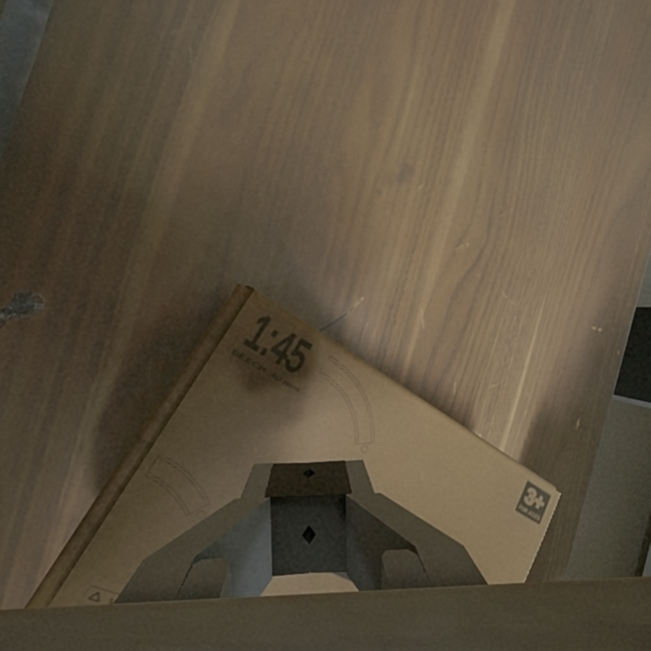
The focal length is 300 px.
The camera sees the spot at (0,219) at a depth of 14.9cm.
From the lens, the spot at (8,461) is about 15.4cm away.
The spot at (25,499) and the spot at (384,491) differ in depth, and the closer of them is the spot at (384,491).
